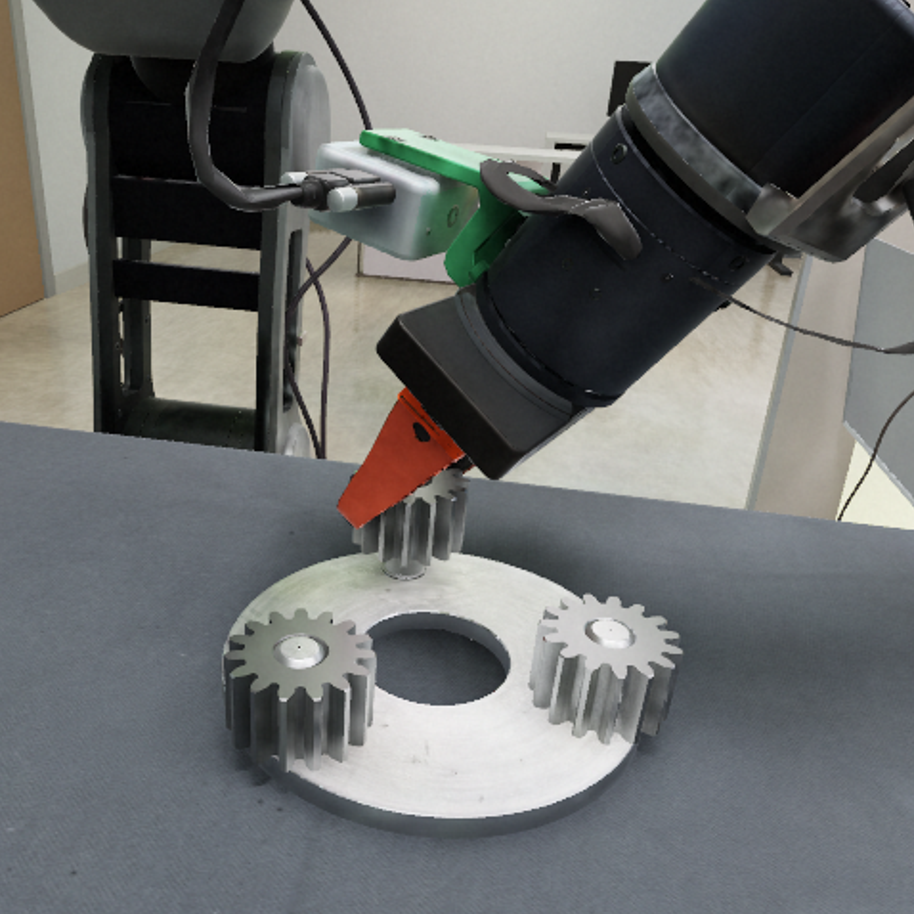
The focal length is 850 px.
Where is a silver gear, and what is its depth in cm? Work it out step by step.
Location: (603, 704)
Opposite edges: (533, 651), (674, 687)
Apparent size = √((674 - 533)² + (687 - 651)²) = 146 px
Actual size ≈ 4.2 cm
Depth = focal length · actual size / apparent size = 850 · 4.2 / 146 = 24.5 cm
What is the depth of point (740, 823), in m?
0.234
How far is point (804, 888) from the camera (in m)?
0.215
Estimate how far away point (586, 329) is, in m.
0.227
